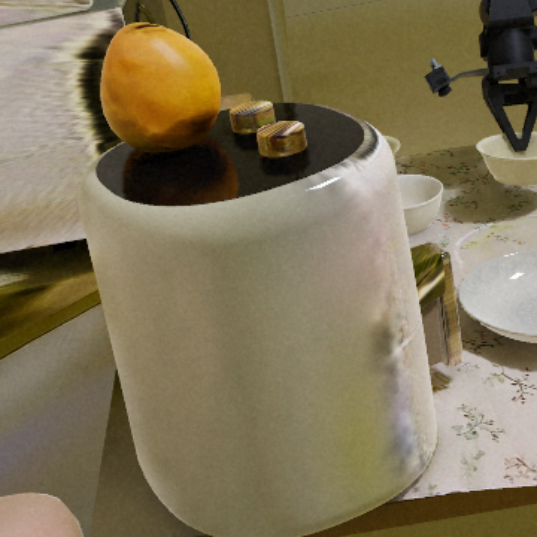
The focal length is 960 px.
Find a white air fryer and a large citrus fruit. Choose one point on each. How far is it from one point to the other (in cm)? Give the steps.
White air fryer: at (313, 400), depth ~ 65.7 cm
Large citrus fruit: at (170, 102), depth ~ 67.6 cm
Gap in the image plane ~ 23.1 cm
Depth gap = 67.6 - 65.7 = 1.9 cm
Straight-line distance = sqrt(gap in the image plane**2 + depth gap**2) = sqrt(23.1**2 + 1.9**2) = 23.2 cm
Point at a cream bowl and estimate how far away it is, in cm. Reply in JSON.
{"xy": [500, 160], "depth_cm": 110.8}
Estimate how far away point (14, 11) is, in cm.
93.7
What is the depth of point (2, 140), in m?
0.985
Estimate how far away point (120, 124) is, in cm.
69.7
